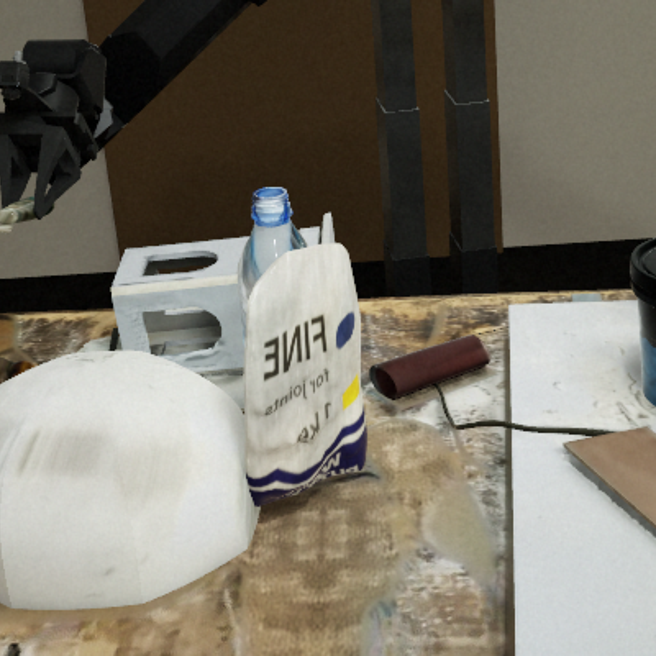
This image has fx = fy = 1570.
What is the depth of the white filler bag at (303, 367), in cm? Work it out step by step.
Physical size ≈ 19.4 cm
Edges: (302, 249), (306, 489)
Size in the image = √((306 - 302)² + (489 - 249)²) = 240 px
Distance from the camera = focal length · physical size / size in the image = 1570 · 19.4 / 240 = 126.9 cm
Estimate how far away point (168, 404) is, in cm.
118.7
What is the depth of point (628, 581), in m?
1.08
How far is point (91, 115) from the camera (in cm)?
166.8
